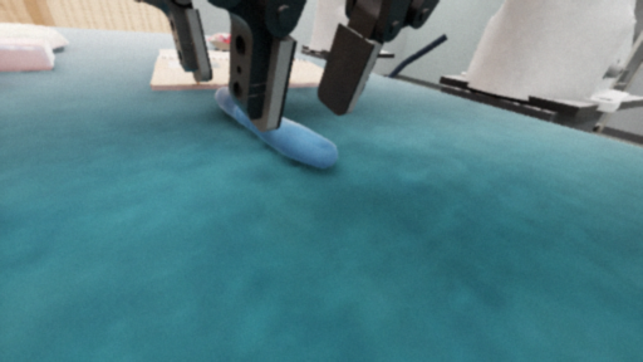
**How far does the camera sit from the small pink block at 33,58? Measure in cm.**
approximately 24.5 centimeters

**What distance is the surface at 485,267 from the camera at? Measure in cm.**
approximately 7.6 centimeters

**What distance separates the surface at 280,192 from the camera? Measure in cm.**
approximately 10.2 centimeters

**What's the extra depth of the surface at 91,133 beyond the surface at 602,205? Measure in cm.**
approximately 2.4 centimeters

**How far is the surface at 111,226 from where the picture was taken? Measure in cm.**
approximately 7.9 centimeters

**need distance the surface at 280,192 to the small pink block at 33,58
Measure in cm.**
approximately 31.6 centimeters

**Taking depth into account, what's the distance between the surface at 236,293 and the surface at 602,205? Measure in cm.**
approximately 15.0 centimeters

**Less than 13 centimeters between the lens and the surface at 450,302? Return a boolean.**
true

